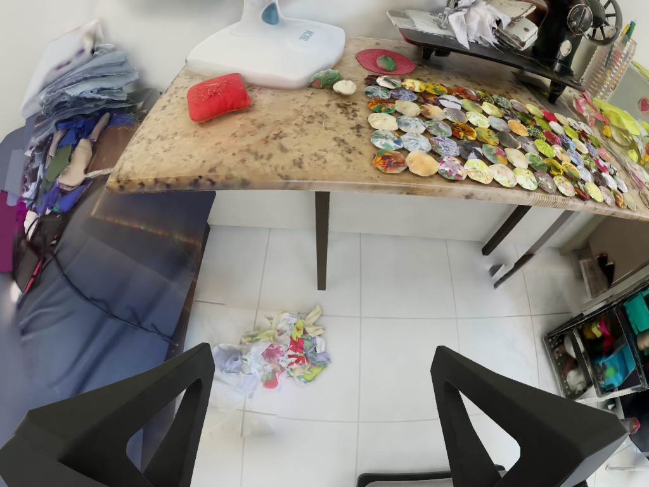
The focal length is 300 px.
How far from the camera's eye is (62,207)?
15.75 inches

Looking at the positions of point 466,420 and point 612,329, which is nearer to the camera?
point 466,420

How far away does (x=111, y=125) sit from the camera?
18.34 inches

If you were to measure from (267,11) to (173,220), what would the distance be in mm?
533

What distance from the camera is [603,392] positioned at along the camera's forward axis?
0.648 meters

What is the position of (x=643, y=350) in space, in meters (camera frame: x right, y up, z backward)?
(1.018, -0.343, -0.506)

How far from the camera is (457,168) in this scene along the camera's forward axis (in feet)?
0.962

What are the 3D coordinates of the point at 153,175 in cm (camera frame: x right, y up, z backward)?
(-19.4, 7.7, -29.5)

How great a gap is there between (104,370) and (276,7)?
0.753 metres

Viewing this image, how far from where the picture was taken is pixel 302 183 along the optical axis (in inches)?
11.58

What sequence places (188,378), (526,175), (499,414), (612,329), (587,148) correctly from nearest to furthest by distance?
(499,414) < (188,378) < (526,175) < (587,148) < (612,329)

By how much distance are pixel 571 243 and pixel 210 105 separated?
59.41 inches

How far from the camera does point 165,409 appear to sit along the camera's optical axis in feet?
2.490

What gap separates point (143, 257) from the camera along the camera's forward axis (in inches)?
23.21

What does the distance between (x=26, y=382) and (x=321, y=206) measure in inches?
26.67

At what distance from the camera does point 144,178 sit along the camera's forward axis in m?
0.293

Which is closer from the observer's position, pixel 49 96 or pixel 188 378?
pixel 188 378
